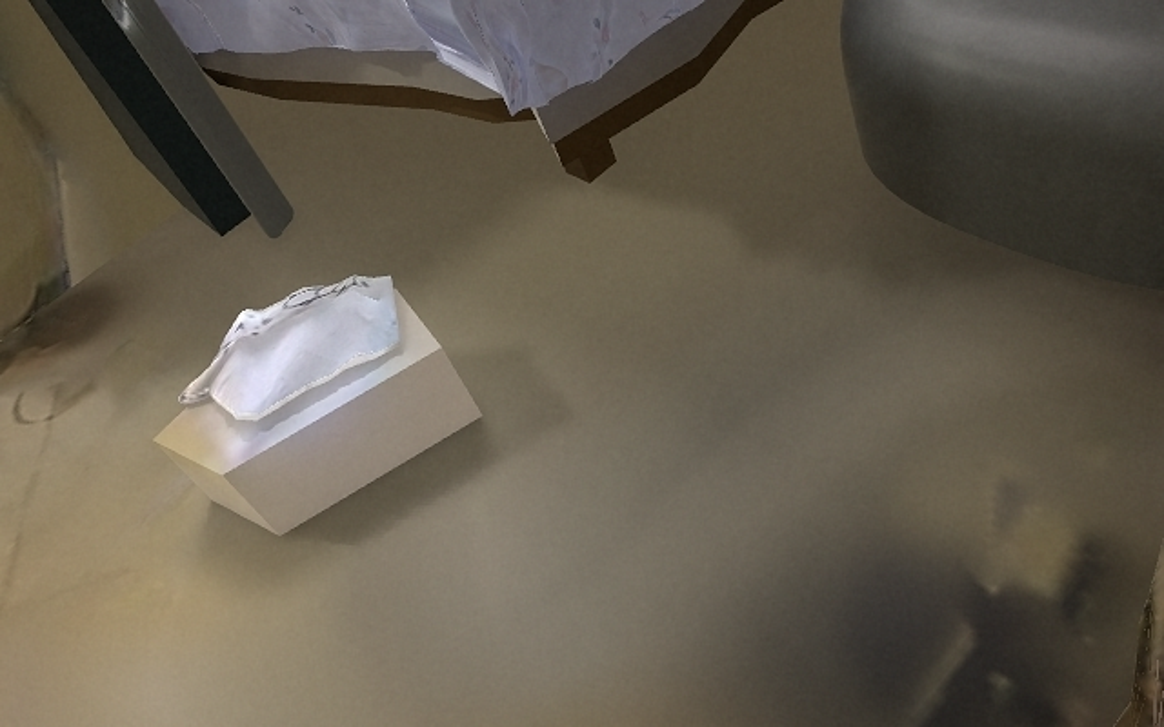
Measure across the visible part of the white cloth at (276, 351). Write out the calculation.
Physical span ≈ 25.0 cm
Edge pixels: (180, 402), (392, 291)
Span in the image = √((392 − 180)² + (402 − 291)²) = 239 px
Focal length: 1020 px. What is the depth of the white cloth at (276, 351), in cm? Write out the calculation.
Distance = focal length × physical span / span in the image = 1020 × 25.0 / 239 = 106.7 cm
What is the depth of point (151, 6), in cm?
124.0
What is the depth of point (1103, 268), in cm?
86.9
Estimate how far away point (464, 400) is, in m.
1.068
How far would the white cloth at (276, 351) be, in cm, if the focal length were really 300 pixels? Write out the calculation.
Distance = focal length × physical span / span in the image = 300 × 25.0 / 239 = 31.4 cm
